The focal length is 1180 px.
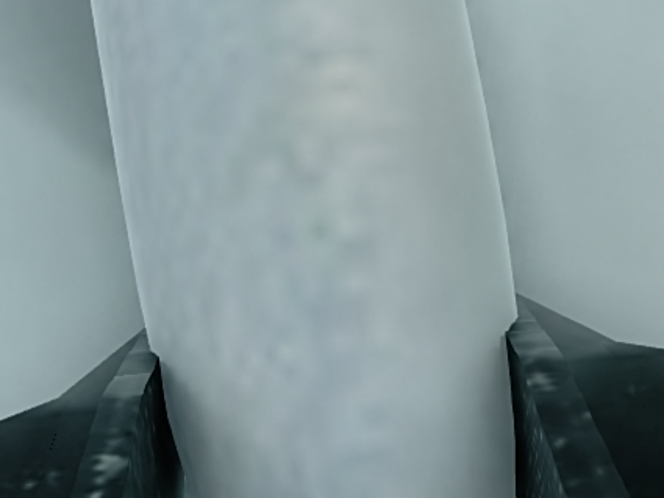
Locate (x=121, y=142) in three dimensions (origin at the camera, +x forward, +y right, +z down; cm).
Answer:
(12.0, -2.1, -1.1)

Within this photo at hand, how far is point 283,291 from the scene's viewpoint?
0.11 m

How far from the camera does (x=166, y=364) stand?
0.377ft

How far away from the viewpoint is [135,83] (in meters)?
0.12

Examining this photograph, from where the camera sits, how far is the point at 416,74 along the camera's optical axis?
0.11m

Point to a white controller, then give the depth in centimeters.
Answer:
(303, 394), 10.5 centimeters

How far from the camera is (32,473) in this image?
0.09 meters

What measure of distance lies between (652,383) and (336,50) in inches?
1.61

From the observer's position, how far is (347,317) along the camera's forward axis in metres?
0.11

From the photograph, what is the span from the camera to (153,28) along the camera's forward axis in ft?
0.38

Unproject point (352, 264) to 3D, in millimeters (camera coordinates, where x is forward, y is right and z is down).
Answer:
(106, 2, 1)

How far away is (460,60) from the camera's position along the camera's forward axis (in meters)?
0.12

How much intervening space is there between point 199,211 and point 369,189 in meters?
0.02

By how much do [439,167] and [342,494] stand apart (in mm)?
32

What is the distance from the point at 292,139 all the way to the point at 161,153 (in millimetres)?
14
